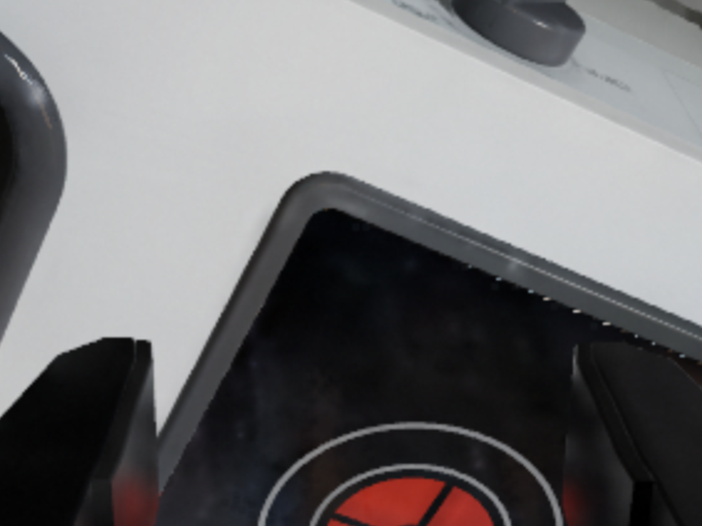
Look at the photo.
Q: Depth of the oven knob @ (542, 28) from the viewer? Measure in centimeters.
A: 33.8 cm.
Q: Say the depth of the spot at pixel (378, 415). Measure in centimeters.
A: 34.5 cm.
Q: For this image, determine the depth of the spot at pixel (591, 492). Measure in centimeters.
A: 14.6 cm.
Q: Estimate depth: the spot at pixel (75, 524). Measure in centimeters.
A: 11.9 cm.
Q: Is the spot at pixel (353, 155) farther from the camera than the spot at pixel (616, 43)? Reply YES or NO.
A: NO.
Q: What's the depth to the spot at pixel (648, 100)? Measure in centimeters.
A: 36.9 cm.
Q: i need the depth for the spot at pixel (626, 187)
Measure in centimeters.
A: 31.3 cm.
